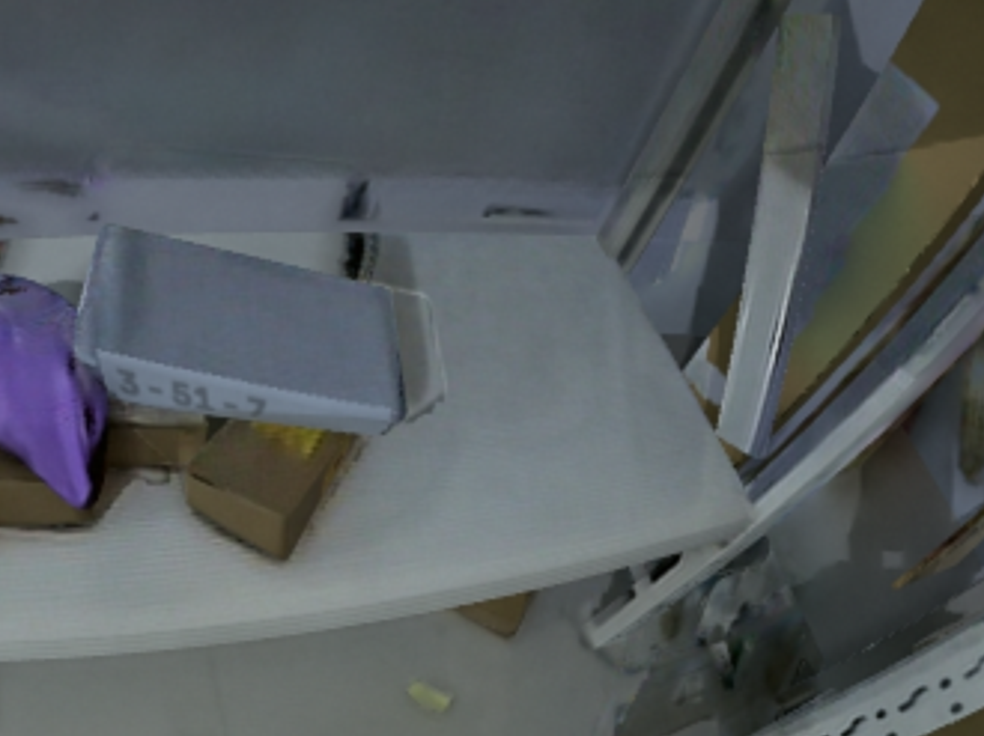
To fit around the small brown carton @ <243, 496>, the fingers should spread 9.0 cm.
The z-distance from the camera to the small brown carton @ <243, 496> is 46.7 cm.
